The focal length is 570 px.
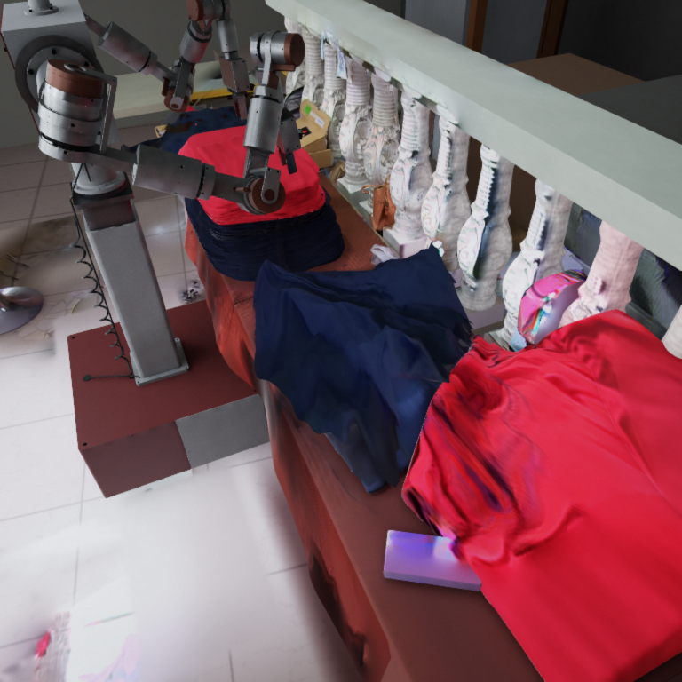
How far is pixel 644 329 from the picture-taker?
3.501ft

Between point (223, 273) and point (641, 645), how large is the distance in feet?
4.53

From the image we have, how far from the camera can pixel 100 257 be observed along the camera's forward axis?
62.42 inches

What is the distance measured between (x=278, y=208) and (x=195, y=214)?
674 millimetres

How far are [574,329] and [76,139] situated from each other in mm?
1015

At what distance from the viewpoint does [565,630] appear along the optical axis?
90.2 centimetres

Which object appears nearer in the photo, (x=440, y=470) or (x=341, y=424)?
(x=440, y=470)

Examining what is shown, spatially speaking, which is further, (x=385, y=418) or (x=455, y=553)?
(x=385, y=418)

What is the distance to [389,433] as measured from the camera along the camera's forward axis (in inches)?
46.92

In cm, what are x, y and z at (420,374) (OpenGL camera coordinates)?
(16.6, -6.9, -118.7)

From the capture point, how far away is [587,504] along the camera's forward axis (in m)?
1.01

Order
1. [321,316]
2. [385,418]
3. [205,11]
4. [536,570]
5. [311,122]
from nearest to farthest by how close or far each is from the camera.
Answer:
[536,570] < [385,418] < [321,316] < [205,11] < [311,122]

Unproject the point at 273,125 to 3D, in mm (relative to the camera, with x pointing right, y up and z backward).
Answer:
(-149, 479, -1265)

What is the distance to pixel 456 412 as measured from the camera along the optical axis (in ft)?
3.82

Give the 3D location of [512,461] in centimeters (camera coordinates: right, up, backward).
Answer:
(33.3, -23.4, -110.4)

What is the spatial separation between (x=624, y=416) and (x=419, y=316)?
0.56 metres

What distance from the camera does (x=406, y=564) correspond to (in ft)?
3.38

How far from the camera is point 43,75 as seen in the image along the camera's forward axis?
109.7cm

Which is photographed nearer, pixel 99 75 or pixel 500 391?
pixel 99 75

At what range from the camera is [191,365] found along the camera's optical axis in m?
1.96

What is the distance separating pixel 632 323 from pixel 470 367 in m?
0.32

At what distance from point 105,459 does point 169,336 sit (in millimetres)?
427

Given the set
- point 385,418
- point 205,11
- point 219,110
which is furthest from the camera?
point 219,110
